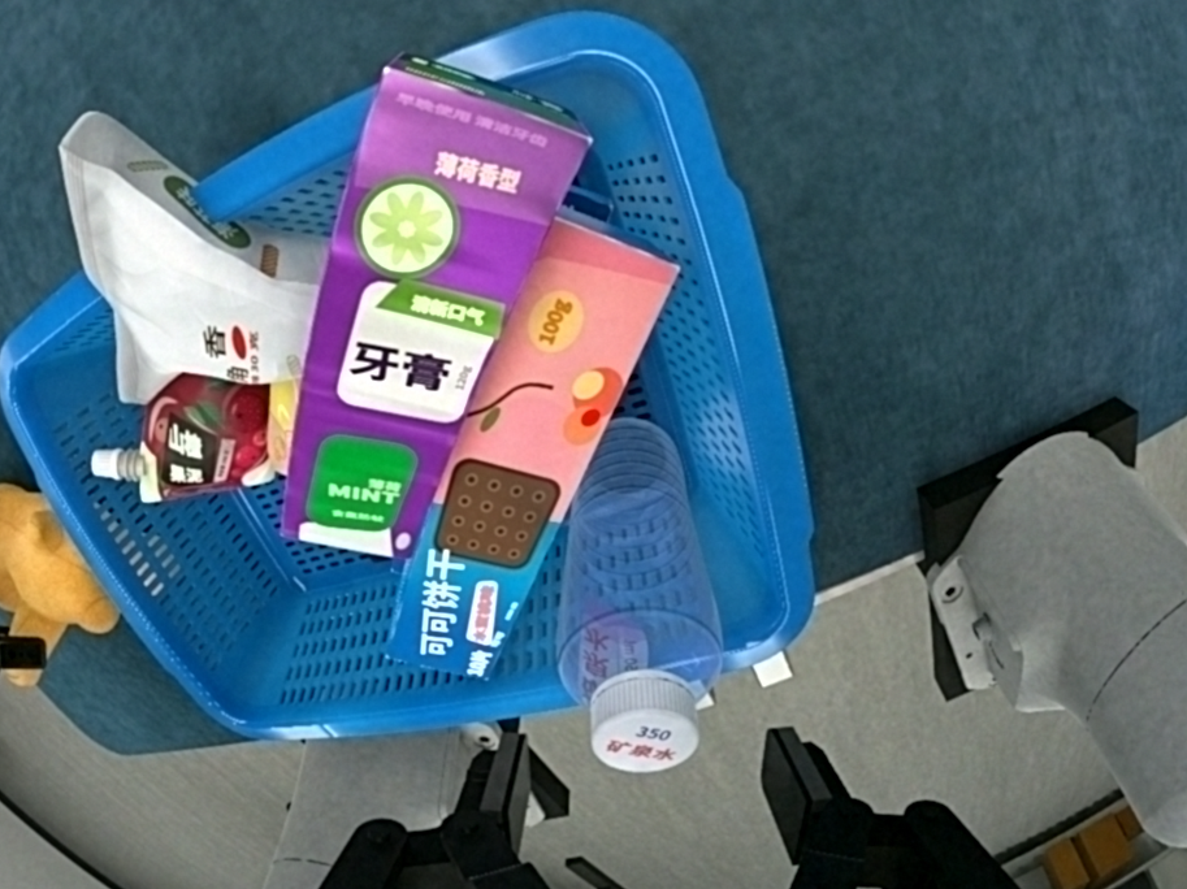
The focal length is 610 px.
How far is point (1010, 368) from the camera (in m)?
0.30
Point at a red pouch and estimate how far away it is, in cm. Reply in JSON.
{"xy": [215, 420], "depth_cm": 22.9}
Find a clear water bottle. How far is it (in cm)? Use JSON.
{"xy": [636, 608], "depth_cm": 18.3}
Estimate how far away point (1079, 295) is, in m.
0.28
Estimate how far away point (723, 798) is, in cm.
173.7
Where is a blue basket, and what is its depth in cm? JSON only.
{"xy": [50, 374], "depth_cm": 21.7}
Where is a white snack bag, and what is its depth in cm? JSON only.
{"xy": [189, 260], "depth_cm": 16.2}
